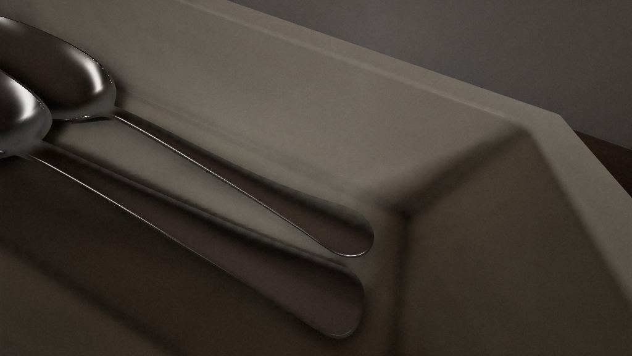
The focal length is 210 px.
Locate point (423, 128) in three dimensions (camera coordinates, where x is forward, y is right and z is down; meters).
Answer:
(0.076, 0.039, -0.018)

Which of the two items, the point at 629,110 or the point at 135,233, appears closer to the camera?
the point at 135,233

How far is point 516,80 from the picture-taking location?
219 mm

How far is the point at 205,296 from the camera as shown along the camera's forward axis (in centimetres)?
6.0

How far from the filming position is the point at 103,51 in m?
0.11

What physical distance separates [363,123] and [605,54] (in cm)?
27.3

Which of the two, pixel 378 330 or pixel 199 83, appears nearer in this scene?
pixel 378 330

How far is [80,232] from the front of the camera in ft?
0.21

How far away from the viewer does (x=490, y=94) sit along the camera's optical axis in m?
0.08

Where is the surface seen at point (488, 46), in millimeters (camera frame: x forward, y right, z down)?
(211, 172, -130)

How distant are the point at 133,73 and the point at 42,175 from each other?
0.06m

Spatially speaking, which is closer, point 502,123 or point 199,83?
point 502,123

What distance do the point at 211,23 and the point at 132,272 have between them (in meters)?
0.09

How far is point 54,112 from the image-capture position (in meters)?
0.09

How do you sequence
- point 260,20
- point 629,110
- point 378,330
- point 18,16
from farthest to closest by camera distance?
point 629,110
point 18,16
point 260,20
point 378,330

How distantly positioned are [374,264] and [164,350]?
0.06m

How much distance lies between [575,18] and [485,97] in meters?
0.22

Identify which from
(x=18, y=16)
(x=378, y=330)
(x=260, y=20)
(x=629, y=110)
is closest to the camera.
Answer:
(x=378, y=330)

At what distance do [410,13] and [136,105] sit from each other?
25.3 cm

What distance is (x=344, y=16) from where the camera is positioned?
0.24 meters

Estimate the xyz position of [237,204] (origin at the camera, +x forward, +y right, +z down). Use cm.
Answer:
(8.2, -3.0, 1.0)

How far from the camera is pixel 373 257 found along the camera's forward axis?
7.9 cm

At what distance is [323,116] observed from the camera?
0.09 metres
